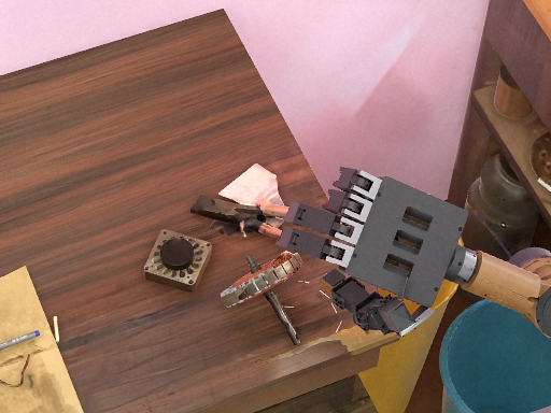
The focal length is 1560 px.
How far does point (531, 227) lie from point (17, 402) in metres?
1.25

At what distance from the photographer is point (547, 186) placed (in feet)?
8.89

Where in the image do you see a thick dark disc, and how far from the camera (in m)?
[174,256], 2.146 m

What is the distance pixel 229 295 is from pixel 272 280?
6.4 centimetres

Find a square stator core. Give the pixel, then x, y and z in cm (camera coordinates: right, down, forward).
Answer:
(170,279), at (-14.4, 10.0, 214.2)

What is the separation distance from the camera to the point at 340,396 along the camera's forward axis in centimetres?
224.4

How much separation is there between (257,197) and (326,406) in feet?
1.04

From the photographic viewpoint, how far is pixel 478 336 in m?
2.79

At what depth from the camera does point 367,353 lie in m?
2.17

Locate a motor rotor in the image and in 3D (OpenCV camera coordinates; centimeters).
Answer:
[268, 279], at (-0.9, 9.6, 204.8)

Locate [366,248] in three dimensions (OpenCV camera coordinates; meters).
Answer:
(0.107, 0.050, 1.831)

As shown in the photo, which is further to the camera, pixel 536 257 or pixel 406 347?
pixel 406 347

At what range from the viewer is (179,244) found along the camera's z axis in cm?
215.8

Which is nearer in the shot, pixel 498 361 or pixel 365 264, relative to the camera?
pixel 365 264

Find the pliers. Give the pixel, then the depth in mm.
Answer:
[249,215], 2217 mm

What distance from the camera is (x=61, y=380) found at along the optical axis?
2.07 m

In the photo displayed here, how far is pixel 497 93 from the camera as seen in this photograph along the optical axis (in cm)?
277.4

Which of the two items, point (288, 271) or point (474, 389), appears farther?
point (474, 389)

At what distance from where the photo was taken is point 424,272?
6.068 feet

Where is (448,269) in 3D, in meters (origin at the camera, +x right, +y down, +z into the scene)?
(0.206, 0.075, 1.855)

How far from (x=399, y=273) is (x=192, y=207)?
18.43 inches
